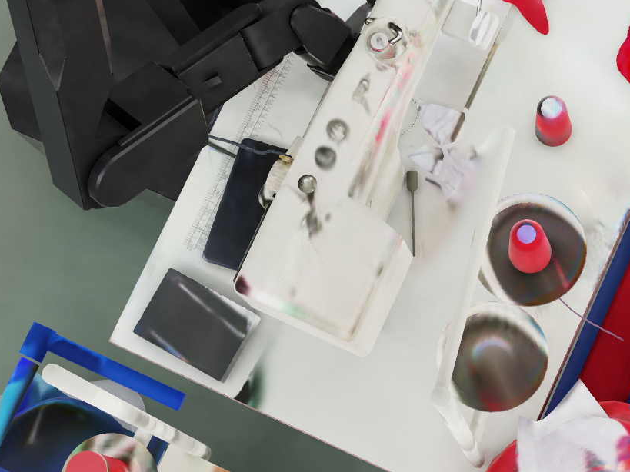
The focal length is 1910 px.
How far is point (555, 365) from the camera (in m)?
2.374
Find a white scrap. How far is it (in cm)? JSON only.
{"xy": [434, 161], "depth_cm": 245.4}
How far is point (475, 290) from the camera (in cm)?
240.8
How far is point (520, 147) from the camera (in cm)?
244.6
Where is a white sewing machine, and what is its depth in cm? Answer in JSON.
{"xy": [338, 196], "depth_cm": 224.1}
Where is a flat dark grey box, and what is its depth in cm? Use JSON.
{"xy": [191, 320], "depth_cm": 241.2}
